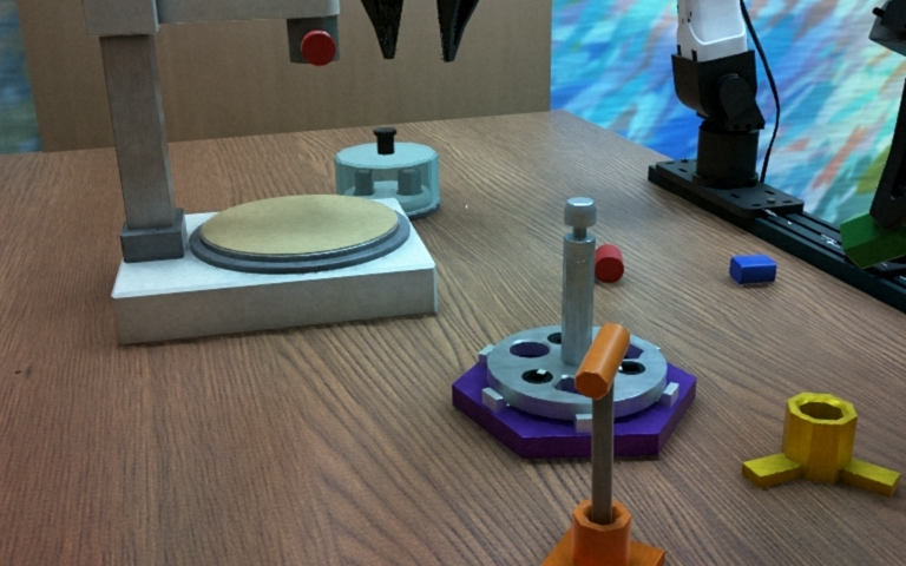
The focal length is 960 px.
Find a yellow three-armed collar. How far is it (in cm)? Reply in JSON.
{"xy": [819, 452], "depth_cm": 54.1}
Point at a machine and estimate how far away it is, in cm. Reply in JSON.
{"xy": [383, 275], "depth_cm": 76.3}
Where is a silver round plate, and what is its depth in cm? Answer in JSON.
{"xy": [551, 377], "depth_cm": 60.4}
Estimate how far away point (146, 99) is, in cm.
75.0
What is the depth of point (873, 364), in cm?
68.5
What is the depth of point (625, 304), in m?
0.80
